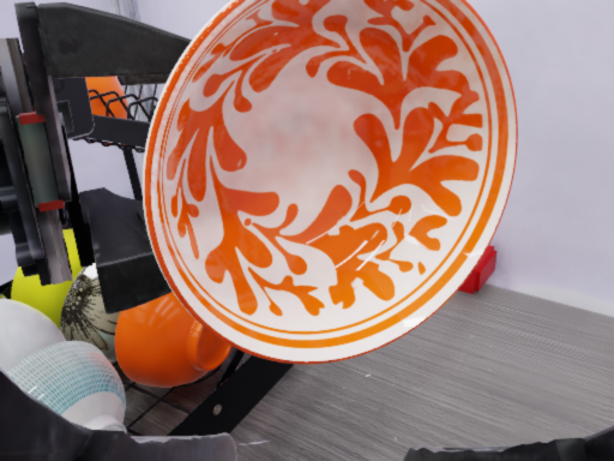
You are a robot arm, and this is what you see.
In camera coordinates, the surface at <161, 394> has a depth of 48 centimeters.
In this image, the depth of the surface at <136, 229> is roughly 21 centimeters.
The distance from the camera to the orange patterned white bowl @ <409, 118> comes out to 19 centimeters.
